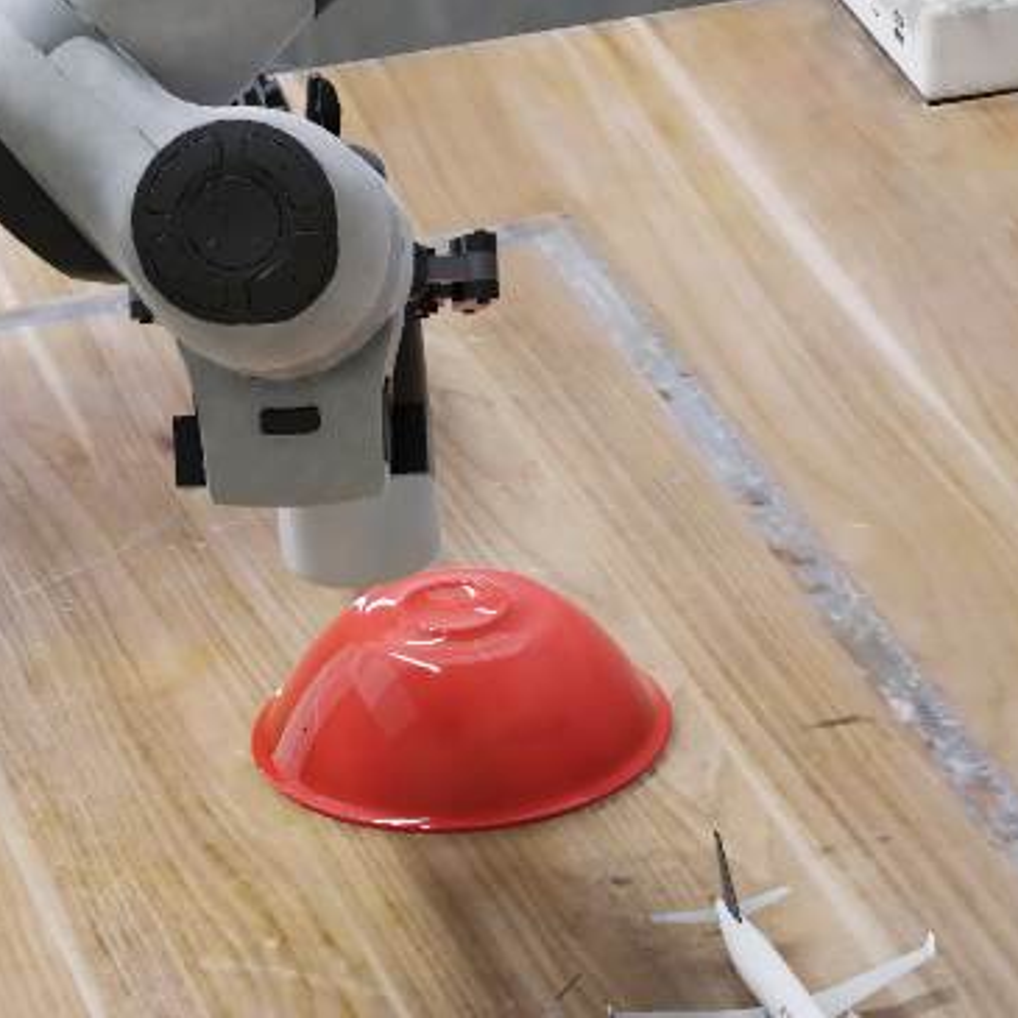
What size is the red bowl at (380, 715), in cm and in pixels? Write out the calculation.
True size: about 15.7 cm
Edge pixels: (254, 726), (649, 677)
Size in pixels = sqrt((649 - 254)^2 + (726 - 677)^2) = 398 px
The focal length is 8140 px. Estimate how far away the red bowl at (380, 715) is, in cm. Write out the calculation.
Depth = focal length * true size / size in pixels = 8140 * 15.7 / 398 = 321.1 cm
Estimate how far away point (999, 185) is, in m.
3.640
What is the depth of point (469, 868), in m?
3.094
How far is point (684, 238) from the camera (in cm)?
360.7
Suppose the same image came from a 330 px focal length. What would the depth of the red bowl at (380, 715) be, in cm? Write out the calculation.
Depth = focal length * true size / size in pixels = 330 * 15.7 / 398 = 13.0 cm
